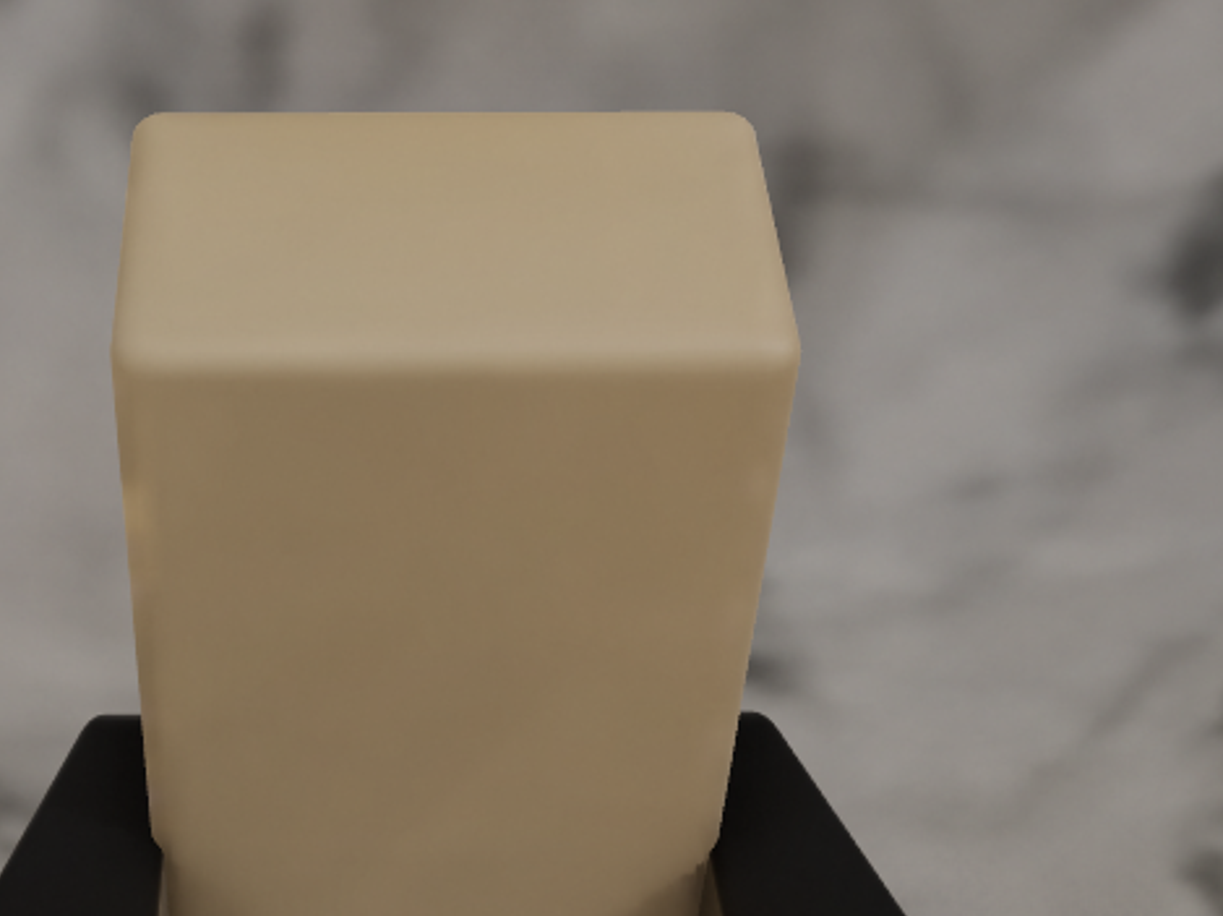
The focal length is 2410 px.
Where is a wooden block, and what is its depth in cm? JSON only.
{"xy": [491, 387], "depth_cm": 8.7}
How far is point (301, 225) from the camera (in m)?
0.091
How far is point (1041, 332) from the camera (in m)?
0.160
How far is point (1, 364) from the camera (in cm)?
16.3
